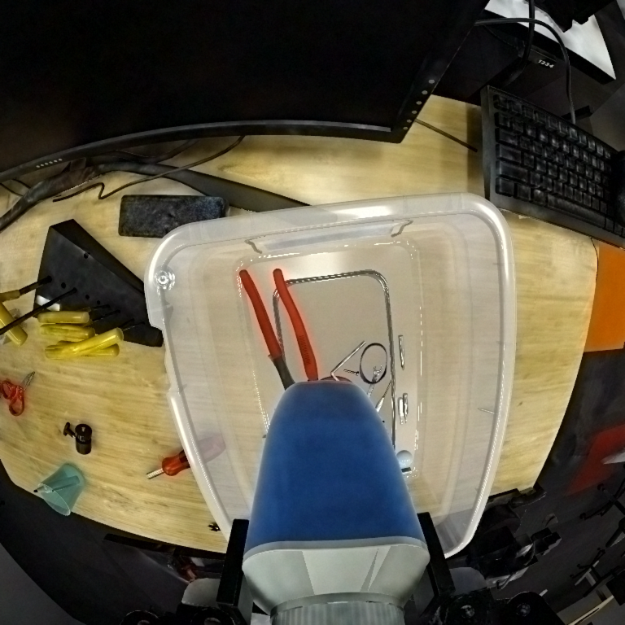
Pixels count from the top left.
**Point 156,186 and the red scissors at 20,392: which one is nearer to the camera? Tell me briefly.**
Point 156,186.

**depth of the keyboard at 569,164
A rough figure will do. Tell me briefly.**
Somewhere near 24 centimeters.

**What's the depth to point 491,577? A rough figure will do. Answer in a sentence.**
The camera is 30 centimeters from point 491,577.

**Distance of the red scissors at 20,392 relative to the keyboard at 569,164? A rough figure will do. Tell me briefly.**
~88 centimeters

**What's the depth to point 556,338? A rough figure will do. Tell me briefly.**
Around 35 centimeters.

